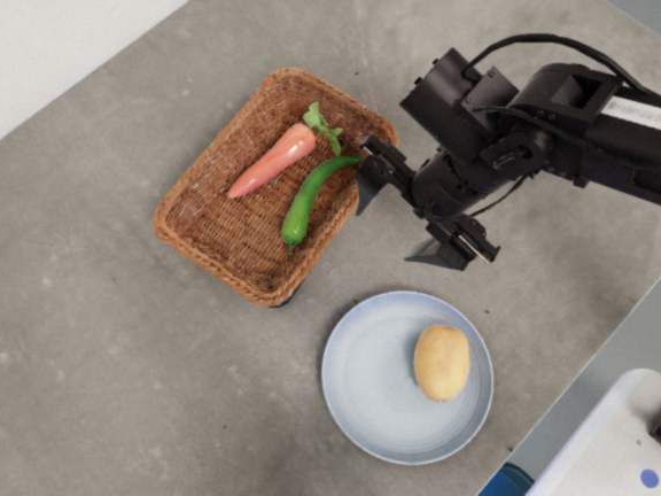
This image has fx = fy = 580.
Along the viewing direction, how far away is the potato at pixel (437,354)? (Unit: centimeters) Tell me briefly. -> 63.5 centimetres, roughly.
Guess how far the spot at pixel (596,171) is from the lens. (Unit: centimeters) Tell me briefly. -> 39.0 centimetres, roughly.
More than 150 centimetres between the camera and the spot at pixel (388,338)? (Y/N) -> N.
The carrot at pixel (297,134) closer than 140 centimetres to the lens? (Y/N) -> Y.
Camera distance of the green chili pepper at pixel (303,204)? (Unit: centimeters) Tell me briefly. -> Maybe 70.8 centimetres.
